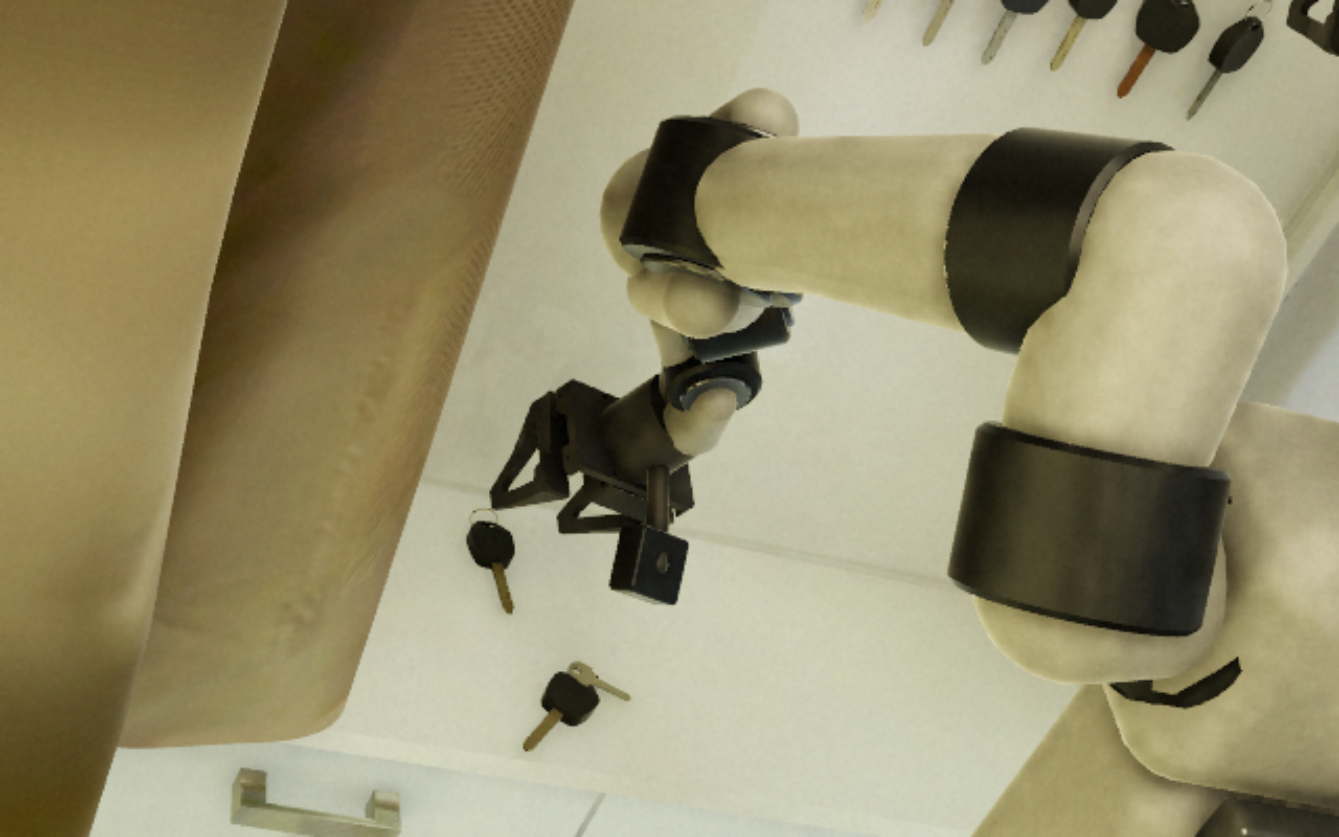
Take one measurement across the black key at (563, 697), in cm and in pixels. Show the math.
Real size ≈ 3.6 cm
Opposite edges: (553, 676), (578, 725)
Size in pixels = sqrt((578 - 553)^2 + (725 - 676)^2) = 55 px
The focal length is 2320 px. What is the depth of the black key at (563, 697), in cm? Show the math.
Distance = focal length * real size / size in pixels = 2320 * 3.6 / 55 = 151.9 cm
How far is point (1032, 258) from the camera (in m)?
0.843
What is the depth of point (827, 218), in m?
0.933
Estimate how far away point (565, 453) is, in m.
1.430
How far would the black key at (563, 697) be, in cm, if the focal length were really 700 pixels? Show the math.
Distance = focal length * real size / size in pixels = 700 * 3.6 / 55 = 45.8 cm
